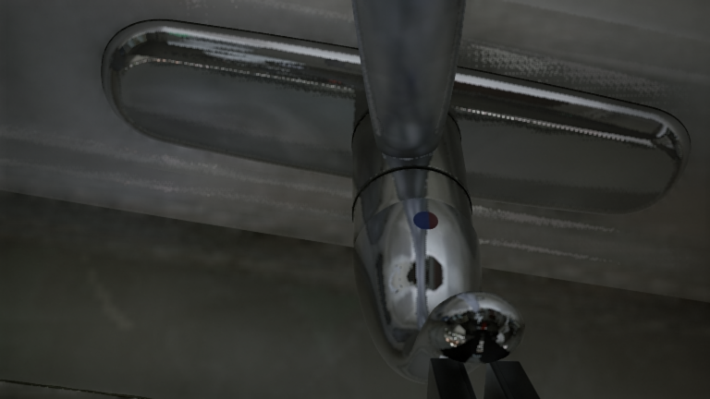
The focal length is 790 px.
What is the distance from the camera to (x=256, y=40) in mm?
314

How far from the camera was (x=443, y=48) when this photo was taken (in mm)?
199

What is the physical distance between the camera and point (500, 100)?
0.32m

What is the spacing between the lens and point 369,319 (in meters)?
0.25

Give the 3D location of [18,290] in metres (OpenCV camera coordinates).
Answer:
(-0.155, 0.042, 0.364)

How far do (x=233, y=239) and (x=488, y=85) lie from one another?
15.6cm

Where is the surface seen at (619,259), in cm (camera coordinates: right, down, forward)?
(13.2, 3.0, 39.1)

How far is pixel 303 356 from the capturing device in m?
0.37

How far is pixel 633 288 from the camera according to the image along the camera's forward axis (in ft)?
1.33

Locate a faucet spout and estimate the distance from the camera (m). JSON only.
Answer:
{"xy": [407, 57], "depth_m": 0.199}

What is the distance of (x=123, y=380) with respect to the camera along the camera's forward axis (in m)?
0.34

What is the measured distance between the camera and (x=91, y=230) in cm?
39.4

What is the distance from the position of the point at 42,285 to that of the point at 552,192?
0.24 meters

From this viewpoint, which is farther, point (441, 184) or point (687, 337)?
point (687, 337)

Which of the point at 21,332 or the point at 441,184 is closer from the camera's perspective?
the point at 441,184

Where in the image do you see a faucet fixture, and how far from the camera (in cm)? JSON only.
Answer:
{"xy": [410, 278], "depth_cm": 24.1}

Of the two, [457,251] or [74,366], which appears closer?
[457,251]

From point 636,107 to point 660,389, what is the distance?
0.515 ft

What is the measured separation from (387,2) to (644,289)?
0.932 ft
